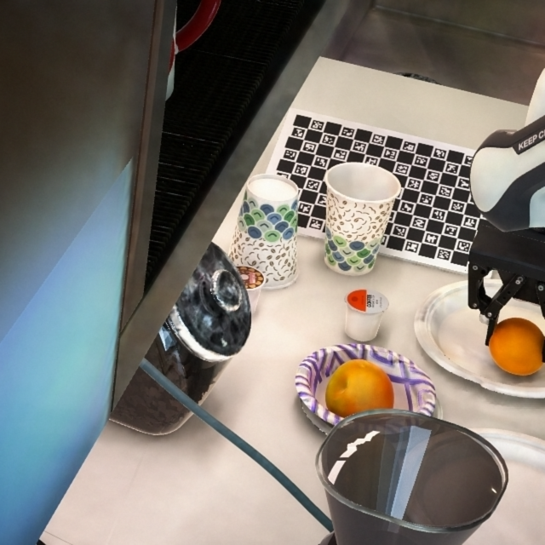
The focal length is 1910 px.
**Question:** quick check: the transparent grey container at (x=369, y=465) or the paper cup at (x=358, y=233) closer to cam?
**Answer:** the transparent grey container

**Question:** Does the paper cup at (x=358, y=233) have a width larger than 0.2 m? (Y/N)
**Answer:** N

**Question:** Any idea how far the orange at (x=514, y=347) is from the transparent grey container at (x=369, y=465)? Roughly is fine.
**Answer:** about 0.7 m

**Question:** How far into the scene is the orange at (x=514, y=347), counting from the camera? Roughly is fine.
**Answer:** about 2.1 m

